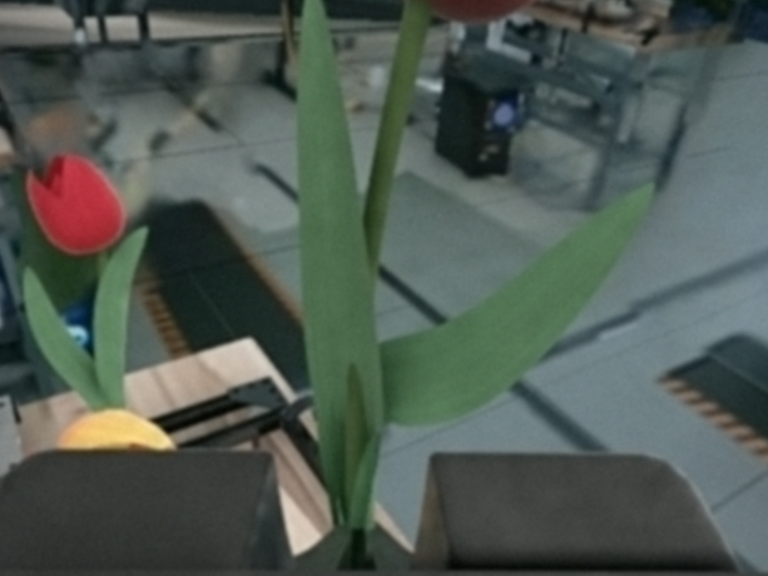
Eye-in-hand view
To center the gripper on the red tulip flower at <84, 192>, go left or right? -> Left.
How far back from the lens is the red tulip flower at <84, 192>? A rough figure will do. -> About 0.30 m.
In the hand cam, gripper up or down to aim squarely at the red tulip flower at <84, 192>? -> Up.
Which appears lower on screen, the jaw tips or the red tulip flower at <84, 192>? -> The jaw tips.
